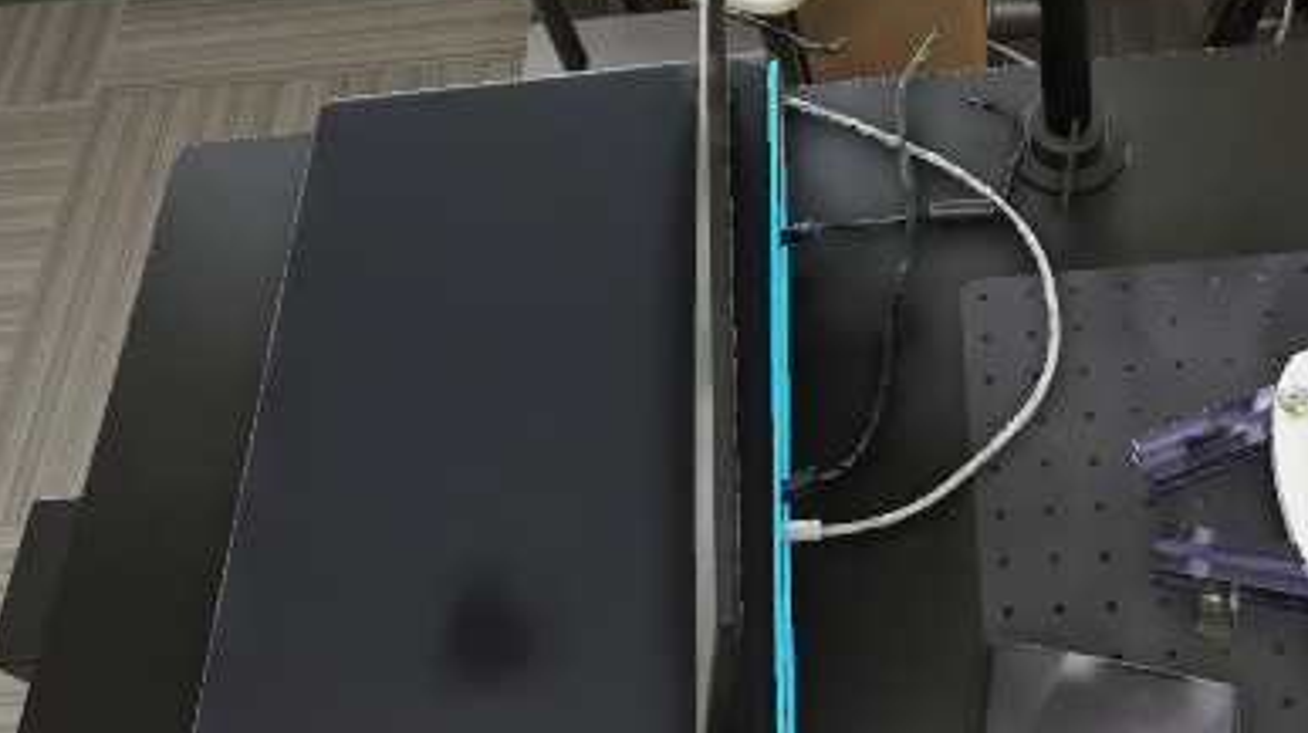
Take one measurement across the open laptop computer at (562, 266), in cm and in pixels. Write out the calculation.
True size ≈ 30.2 cm
Edge pixels: (284, 271), (787, 263)
Apparent size = √((787 − 284)² + (271 − 263)²) = 503 px
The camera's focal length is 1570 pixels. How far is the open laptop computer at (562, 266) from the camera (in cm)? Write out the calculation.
Distance from the camera = focal length × true size ÷ apparent size = 1570 × 30.2 ÷ 503 = 94.3 cm
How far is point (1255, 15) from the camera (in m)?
1.829
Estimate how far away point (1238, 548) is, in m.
0.758
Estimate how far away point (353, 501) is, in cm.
84.1
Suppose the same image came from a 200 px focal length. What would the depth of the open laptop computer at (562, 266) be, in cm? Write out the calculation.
Distance from the camera = focal length × true size ÷ apparent size = 200 × 30.2 ÷ 503 = 12.0 cm
